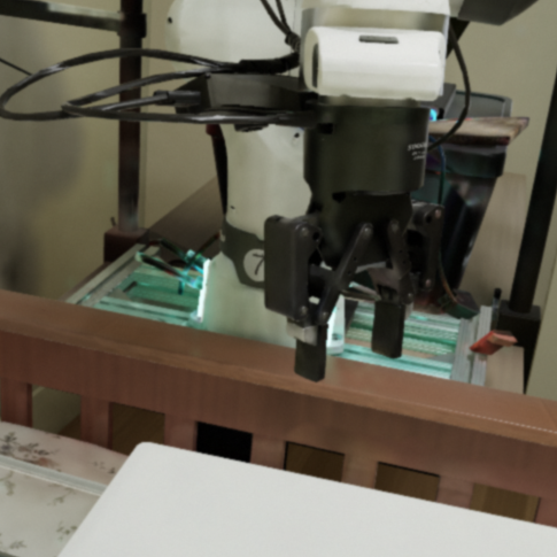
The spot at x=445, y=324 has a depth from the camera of 1.110 m.
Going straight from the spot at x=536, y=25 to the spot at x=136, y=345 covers 1.514 m.
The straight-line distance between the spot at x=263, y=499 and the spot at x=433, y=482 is 1.914 m.
